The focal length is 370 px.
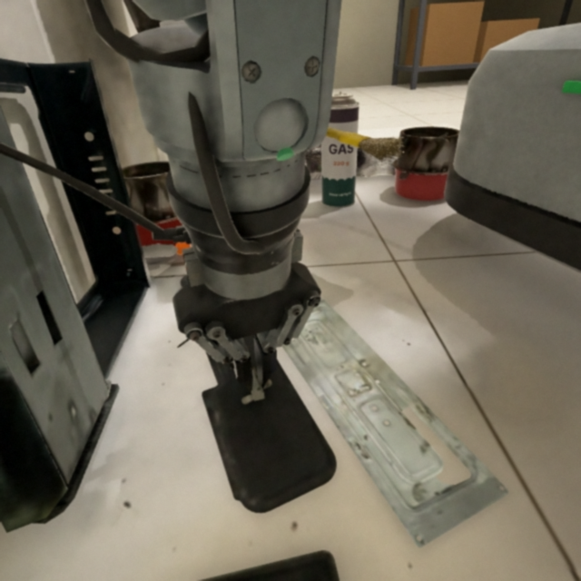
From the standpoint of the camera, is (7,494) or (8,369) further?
(7,494)

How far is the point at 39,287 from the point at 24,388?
60 millimetres

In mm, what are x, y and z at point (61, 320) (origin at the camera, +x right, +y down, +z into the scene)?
(-149, 20, 238)

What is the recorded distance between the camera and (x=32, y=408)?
7.89 inches

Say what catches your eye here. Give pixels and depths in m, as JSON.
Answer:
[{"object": "silver metal plate", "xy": [415, 503], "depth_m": 0.249}, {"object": "yellow brush", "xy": [379, 152], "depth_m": 0.407}]

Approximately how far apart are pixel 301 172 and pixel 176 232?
0.389 feet

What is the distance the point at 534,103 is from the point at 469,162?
0.347ft

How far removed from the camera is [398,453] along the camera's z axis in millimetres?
280

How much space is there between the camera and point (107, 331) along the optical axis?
40.8 centimetres

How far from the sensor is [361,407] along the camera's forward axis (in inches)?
12.50

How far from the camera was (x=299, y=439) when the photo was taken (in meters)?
0.288

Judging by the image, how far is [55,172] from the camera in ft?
0.665

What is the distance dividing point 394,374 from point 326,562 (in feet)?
0.556

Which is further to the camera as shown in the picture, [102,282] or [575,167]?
[102,282]

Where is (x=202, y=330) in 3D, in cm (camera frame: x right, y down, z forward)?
(-5.4, 2.5, 22.6)

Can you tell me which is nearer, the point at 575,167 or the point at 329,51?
the point at 329,51

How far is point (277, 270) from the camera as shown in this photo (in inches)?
7.75

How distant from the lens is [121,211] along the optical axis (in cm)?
22.6
